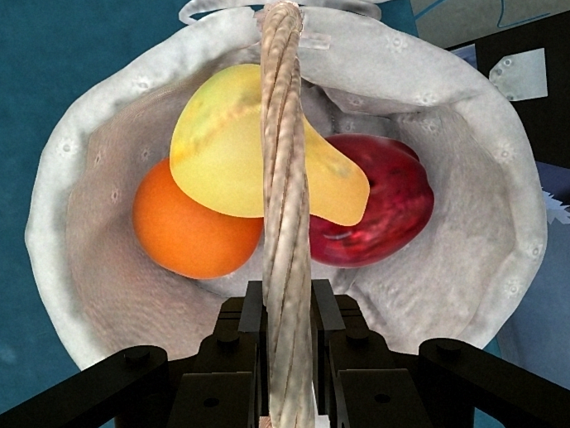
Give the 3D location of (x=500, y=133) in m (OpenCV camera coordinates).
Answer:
(0.092, -0.034, 0.224)

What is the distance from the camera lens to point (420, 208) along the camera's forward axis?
0.290 metres

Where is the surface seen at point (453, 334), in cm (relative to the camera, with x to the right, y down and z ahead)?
(8.1, 5.7, 25.2)

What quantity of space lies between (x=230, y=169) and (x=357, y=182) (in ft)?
0.195

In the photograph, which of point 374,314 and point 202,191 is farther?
point 374,314

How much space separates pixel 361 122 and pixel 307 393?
0.225 metres

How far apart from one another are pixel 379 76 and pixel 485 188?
76 millimetres

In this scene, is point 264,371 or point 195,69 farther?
point 195,69

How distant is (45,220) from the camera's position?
232 millimetres

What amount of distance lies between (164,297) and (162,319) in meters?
0.020

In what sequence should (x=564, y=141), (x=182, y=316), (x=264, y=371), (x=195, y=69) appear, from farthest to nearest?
(x=564, y=141), (x=182, y=316), (x=195, y=69), (x=264, y=371)

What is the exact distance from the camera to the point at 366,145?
0.284 m

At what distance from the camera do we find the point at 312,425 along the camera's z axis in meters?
0.138

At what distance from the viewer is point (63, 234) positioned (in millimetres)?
238

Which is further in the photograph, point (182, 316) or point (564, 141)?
point (564, 141)

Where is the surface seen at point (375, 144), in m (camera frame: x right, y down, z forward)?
(0.049, -0.038, 0.287)

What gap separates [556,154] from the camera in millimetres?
515

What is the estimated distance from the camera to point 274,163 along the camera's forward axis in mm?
137

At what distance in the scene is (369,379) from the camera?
89mm

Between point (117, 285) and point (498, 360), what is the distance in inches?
8.84

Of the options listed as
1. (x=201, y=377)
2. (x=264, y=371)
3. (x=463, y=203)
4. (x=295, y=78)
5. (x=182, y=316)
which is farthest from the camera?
(x=182, y=316)

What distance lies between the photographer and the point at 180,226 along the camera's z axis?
0.894 feet
